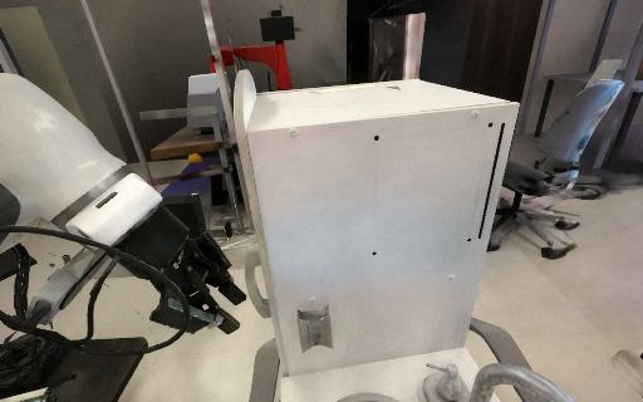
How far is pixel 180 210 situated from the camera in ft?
6.287

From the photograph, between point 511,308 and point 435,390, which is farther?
point 511,308

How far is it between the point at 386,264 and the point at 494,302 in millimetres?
1630

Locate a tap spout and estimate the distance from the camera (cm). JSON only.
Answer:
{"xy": [546, 391], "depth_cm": 27.6}

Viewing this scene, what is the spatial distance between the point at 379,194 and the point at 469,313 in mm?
263

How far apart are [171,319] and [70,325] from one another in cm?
201.3

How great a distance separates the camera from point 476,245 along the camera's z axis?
0.408m

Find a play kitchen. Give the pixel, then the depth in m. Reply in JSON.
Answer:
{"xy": [362, 177], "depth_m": 0.341}

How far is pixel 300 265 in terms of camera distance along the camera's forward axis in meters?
0.384

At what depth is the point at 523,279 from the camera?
1831mm

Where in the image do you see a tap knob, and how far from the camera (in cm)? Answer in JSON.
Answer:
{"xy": [446, 382], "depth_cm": 40.5}

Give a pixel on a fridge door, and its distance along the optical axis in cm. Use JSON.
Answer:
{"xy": [255, 258], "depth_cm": 40.4}

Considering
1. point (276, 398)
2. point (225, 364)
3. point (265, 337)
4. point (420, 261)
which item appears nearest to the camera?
point (420, 261)

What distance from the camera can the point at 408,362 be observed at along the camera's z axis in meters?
0.481

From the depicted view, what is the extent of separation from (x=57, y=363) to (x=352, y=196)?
79.5 cm

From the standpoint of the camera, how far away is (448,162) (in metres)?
0.347

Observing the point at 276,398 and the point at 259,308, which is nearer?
the point at 259,308

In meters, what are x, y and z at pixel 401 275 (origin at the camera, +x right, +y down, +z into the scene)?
(0.107, 0.101, 0.414)

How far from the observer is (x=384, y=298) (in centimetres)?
42.9

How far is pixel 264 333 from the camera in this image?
162.2 centimetres

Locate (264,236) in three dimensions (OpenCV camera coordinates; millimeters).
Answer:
(-67, 42, 361)
